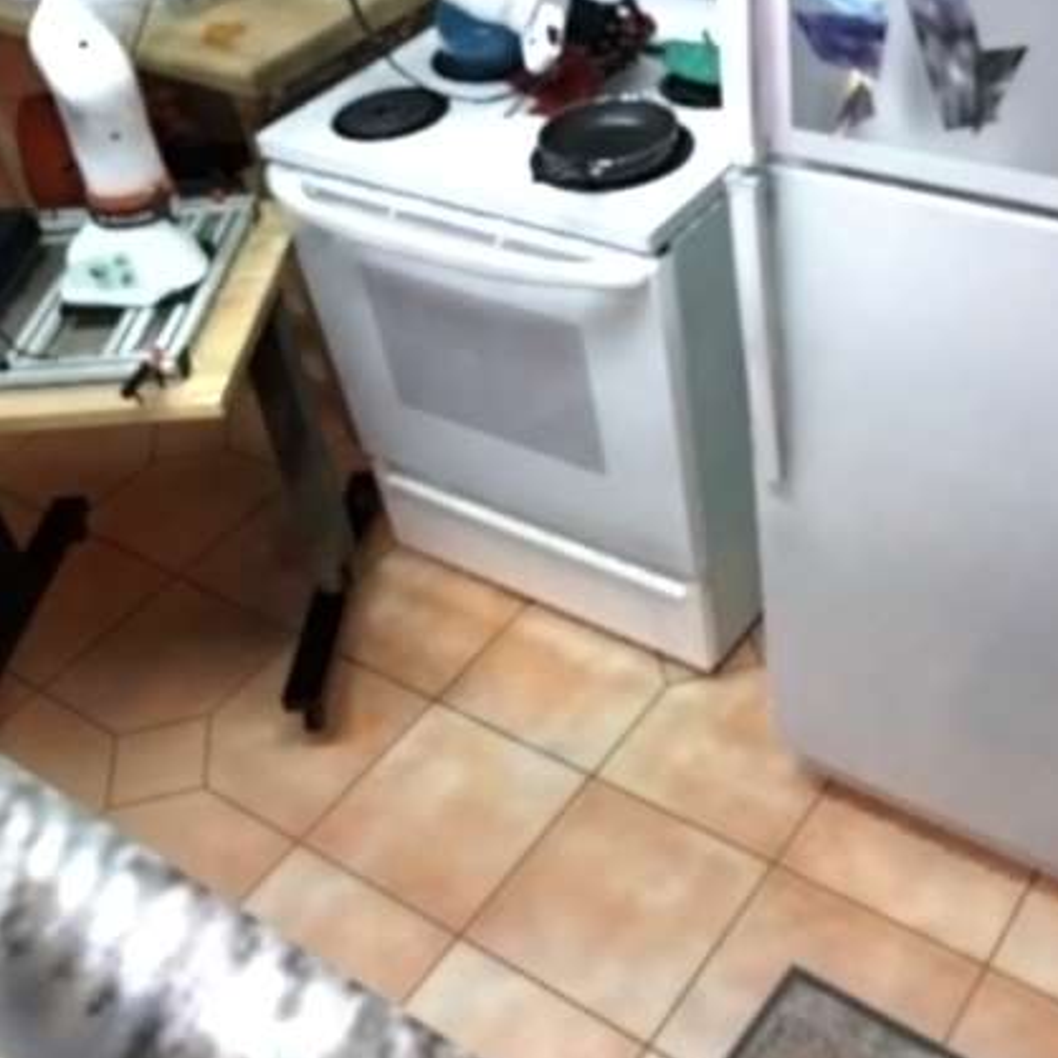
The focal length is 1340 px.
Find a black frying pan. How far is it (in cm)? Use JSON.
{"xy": [623, 135], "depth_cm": 195.5}
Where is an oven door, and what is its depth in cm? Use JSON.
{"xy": [545, 317], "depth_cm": 200.7}
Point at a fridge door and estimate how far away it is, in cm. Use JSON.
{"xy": [985, 461], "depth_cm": 153.9}
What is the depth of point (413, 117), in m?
2.093
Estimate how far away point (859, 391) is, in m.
1.582
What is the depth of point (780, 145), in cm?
143.0
